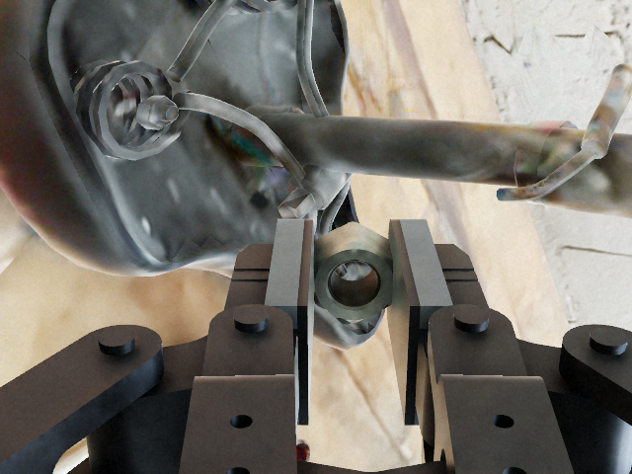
measured depth of the metal nut at pixel (344, 298):
6 in.
measured depth of the point at (165, 42):
15 in.
measured depth of the point at (464, 180):
13 in.
measured depth of the point at (442, 341):
5 in.
measured depth of the point at (449, 454):
4 in.
